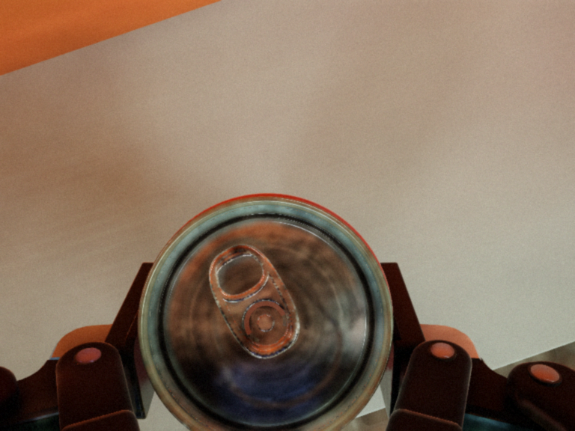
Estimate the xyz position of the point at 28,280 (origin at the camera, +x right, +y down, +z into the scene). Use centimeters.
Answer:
(-11.7, 3.0, 24.6)

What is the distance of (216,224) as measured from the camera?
0.388ft

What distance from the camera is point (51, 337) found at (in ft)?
0.795

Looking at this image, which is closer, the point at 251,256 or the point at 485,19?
the point at 251,256

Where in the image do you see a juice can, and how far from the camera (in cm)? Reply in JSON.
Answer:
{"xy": [226, 343], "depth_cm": 11.4}

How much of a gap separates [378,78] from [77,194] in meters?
0.148

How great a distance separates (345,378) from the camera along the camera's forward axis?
115 mm

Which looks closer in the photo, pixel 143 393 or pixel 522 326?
pixel 143 393

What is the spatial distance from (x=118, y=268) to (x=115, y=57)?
99 mm

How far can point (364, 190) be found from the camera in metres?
0.245

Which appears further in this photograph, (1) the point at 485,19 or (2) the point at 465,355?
(1) the point at 485,19

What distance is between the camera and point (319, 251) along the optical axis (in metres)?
0.116

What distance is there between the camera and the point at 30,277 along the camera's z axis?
0.246 m

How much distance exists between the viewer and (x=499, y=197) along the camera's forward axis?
0.797 feet

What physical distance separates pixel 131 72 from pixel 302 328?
18.4 cm

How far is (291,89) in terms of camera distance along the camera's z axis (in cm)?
25.1

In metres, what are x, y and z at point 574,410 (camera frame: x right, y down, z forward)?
(0.049, 0.033, 0.093)

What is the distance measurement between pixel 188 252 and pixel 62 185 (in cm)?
15.6
